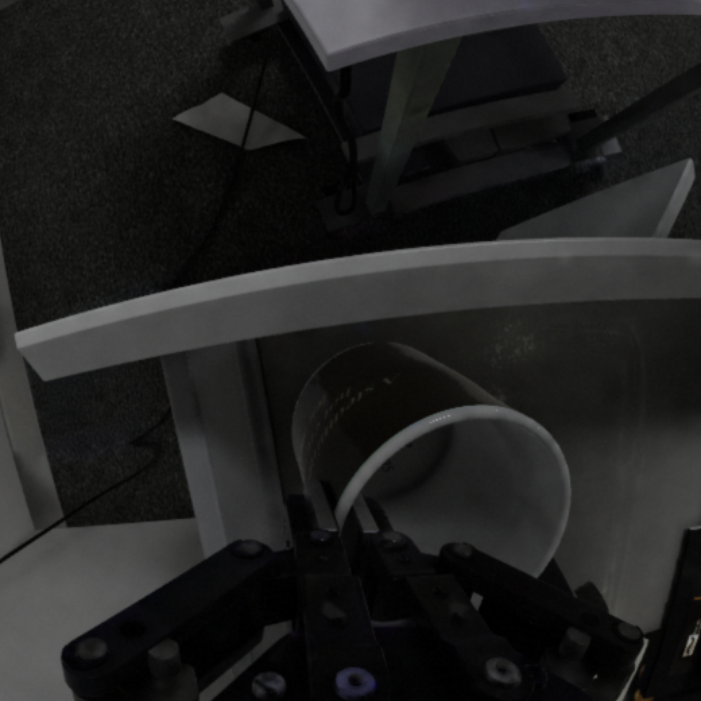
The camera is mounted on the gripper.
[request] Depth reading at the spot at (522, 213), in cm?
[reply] ~96.3 centimetres
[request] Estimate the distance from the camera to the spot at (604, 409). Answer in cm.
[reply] ~28.5 centimetres
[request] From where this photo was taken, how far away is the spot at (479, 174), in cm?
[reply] ~86.0 centimetres
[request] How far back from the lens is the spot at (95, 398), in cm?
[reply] ~97.7 centimetres
